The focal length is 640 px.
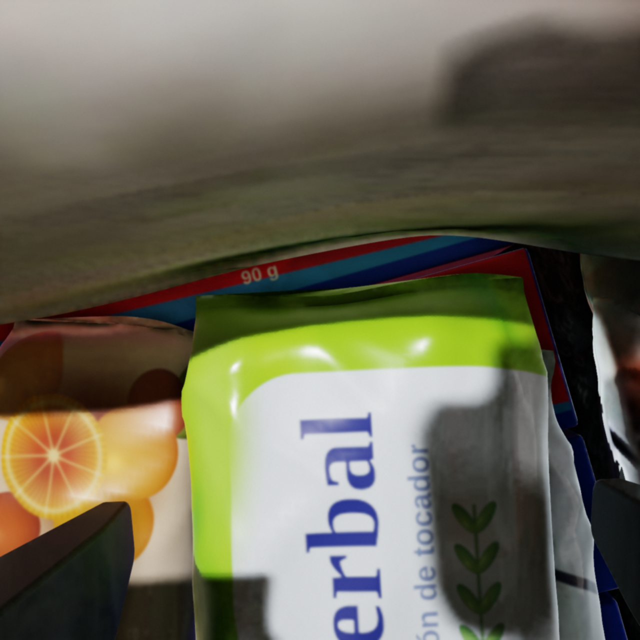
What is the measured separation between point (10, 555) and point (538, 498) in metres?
0.07

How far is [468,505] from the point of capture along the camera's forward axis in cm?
9.6

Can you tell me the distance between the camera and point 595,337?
6.20 inches

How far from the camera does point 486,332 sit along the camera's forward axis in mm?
98

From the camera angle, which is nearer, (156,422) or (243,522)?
(243,522)

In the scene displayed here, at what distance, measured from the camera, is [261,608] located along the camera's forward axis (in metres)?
0.10

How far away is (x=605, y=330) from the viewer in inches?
6.12

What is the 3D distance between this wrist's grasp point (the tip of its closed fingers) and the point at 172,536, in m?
0.04

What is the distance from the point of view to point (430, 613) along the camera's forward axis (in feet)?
0.32

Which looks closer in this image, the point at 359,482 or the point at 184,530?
the point at 359,482

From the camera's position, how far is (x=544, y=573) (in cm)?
9.8

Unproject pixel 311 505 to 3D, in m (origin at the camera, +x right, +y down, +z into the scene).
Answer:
(-0.001, 0.028, 0.097)

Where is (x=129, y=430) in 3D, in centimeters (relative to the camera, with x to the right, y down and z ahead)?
(-3.8, 2.2, 12.6)

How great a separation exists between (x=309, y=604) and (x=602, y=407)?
9.8cm

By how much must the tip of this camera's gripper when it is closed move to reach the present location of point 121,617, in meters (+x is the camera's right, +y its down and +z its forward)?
(-0.046, 0.024, 0.017)

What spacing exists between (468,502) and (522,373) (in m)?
0.02

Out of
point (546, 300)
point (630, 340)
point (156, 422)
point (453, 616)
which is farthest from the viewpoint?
point (546, 300)

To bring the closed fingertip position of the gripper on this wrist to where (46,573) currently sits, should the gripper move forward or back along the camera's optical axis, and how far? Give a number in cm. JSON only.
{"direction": "back", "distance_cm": 3.2}

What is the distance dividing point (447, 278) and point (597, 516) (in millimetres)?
47

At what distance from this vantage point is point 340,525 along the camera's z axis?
0.319ft

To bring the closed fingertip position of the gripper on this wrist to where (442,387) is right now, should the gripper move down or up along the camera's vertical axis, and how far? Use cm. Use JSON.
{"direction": "up", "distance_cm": 2.4}

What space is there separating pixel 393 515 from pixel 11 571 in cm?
5.2

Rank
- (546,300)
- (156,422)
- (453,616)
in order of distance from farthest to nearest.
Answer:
(546,300) > (156,422) > (453,616)

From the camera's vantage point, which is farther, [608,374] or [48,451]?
[608,374]

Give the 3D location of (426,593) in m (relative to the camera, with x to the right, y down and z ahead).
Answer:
(0.016, 0.041, 0.096)

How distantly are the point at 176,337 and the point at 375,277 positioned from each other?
0.159ft

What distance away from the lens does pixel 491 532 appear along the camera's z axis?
0.316 ft
